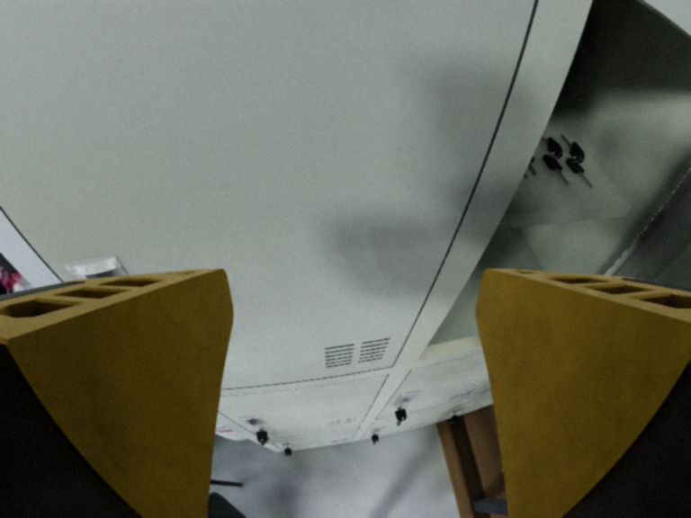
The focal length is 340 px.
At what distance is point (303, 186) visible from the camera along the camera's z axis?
153 mm

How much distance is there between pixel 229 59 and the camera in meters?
0.098

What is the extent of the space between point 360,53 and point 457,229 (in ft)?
0.421

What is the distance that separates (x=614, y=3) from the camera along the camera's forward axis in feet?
0.775

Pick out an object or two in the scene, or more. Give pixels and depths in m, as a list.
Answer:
- locker key [553,165]: 0.328 m
- grey locker [466,372]: 0.541 m

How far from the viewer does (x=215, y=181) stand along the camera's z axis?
140 mm

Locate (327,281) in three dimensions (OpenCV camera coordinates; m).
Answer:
(-0.012, 0.015, 0.222)

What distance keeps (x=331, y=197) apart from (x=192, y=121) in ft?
0.246

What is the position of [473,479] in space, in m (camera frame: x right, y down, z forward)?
(0.498, 0.858, 1.046)

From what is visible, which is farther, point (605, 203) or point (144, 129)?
point (605, 203)

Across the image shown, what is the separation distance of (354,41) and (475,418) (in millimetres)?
1390

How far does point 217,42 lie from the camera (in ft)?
0.302

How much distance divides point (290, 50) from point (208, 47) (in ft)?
0.094

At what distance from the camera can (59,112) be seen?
91 mm

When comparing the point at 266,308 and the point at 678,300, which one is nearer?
the point at 678,300

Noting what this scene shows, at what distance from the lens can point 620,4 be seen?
22.9 centimetres

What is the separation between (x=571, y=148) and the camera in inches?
13.74

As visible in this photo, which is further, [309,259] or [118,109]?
[309,259]
